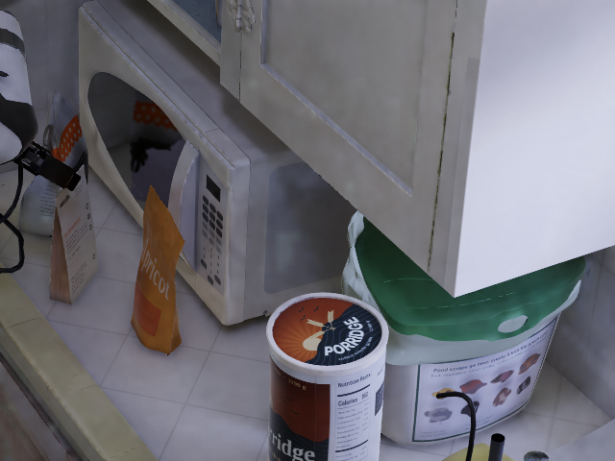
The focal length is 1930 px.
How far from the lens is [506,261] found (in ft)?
6.438

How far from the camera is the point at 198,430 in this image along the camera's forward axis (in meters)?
2.281

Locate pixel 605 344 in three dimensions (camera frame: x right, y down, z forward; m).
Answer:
(0.357, 0.136, 2.311)

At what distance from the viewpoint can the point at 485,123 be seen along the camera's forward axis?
1.845m

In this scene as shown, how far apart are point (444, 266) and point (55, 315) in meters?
0.685

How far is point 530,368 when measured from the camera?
2.288 meters

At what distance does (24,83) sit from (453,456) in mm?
635

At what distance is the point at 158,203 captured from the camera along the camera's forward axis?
2363 mm

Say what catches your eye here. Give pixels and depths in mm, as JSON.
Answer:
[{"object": "orange packet", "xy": [158, 250], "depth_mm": 2352}, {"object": "instant coffee box", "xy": [80, 245], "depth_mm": 2468}]

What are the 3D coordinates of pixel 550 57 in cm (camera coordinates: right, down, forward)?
(23.2, -16.6, 184.5)

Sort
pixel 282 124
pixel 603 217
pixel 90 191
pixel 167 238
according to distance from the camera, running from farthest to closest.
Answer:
1. pixel 90 191
2. pixel 167 238
3. pixel 282 124
4. pixel 603 217

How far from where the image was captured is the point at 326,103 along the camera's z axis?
2.092m

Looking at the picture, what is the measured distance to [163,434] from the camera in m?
2.272

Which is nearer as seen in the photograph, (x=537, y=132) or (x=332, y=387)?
(x=537, y=132)

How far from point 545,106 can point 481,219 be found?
0.424 feet

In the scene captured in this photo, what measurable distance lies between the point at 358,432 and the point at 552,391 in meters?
0.397

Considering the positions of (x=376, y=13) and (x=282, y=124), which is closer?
(x=376, y=13)

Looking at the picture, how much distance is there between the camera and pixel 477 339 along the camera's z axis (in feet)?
7.087
